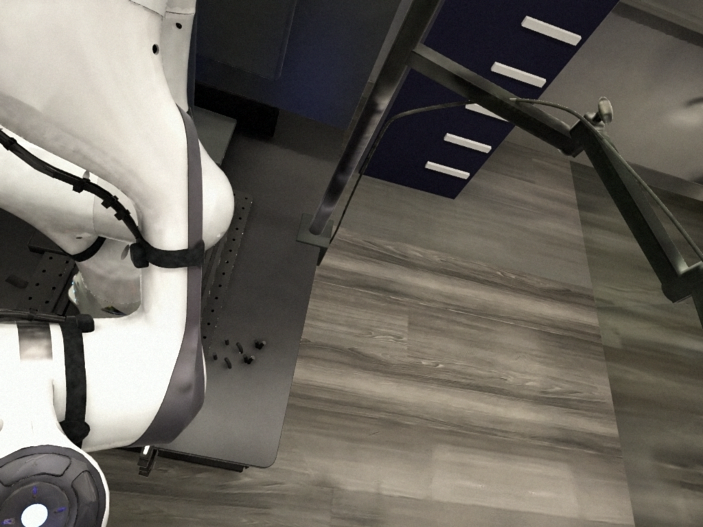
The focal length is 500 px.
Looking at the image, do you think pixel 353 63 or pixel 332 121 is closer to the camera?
pixel 353 63

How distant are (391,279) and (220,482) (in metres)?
0.931

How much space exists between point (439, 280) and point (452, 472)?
2.363 feet

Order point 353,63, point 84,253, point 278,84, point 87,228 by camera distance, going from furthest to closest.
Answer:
point 278,84
point 353,63
point 84,253
point 87,228

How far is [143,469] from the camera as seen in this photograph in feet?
2.593

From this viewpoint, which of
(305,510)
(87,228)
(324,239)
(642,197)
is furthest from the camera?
(305,510)

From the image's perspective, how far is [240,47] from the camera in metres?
0.860

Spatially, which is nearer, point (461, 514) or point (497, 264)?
point (461, 514)

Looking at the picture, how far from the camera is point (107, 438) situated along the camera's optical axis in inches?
13.56

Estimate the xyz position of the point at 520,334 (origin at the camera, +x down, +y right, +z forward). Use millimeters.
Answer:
(286, 682, 2011)

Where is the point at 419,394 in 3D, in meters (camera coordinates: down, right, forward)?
(0.463, 0.238, 1.756)

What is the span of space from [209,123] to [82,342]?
78.9 cm

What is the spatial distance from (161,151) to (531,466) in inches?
71.55

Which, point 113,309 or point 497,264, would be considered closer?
point 113,309

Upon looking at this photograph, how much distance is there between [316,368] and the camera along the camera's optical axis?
1.688 meters

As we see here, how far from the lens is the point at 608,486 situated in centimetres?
181.4

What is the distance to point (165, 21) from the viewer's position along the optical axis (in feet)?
1.393

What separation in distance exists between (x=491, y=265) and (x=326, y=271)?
73.8cm

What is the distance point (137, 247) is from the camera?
34.4 cm

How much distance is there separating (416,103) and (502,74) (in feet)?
0.998

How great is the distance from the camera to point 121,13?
25.3 cm

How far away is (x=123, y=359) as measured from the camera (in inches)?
13.59

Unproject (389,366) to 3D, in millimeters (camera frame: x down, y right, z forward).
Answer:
(367, 135, 1772)
